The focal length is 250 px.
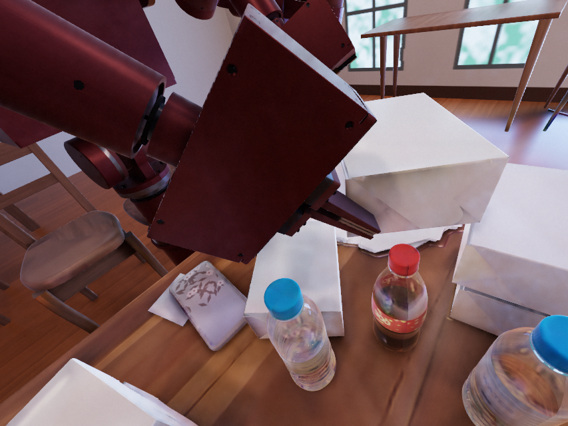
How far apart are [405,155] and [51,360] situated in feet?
6.07

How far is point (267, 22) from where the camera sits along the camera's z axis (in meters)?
0.12

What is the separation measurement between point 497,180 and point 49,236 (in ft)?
5.58

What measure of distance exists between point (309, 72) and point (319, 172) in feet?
0.17

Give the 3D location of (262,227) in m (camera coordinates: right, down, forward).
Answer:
(-0.014, 0.010, 0.174)

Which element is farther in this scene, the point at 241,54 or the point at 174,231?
the point at 174,231

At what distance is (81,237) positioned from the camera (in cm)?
122.3

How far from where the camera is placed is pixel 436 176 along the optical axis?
0.19 meters

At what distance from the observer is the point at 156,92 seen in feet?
0.46

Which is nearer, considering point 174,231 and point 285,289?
point 174,231

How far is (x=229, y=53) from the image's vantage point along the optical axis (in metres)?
0.10

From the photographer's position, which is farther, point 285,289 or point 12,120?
point 12,120

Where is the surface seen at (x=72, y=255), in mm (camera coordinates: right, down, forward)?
(-873, 176, 1120)

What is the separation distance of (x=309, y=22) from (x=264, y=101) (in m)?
0.25

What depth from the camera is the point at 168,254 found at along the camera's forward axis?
2.314ft

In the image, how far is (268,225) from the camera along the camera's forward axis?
0.568 feet

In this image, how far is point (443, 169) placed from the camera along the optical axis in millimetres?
183
